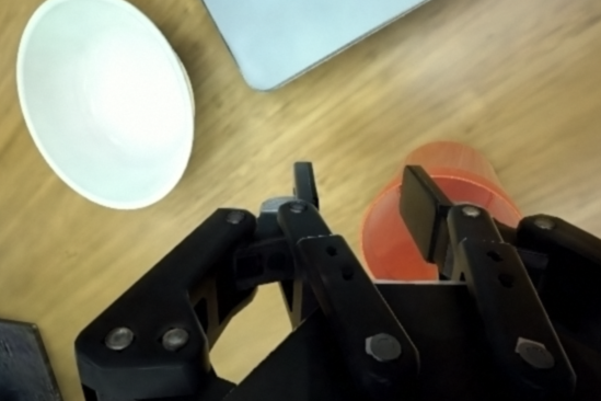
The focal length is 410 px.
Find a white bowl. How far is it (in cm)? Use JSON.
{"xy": [127, 89], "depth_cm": 33.5}
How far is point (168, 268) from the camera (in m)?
0.096
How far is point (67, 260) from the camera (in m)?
0.440
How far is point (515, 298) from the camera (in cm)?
8.2
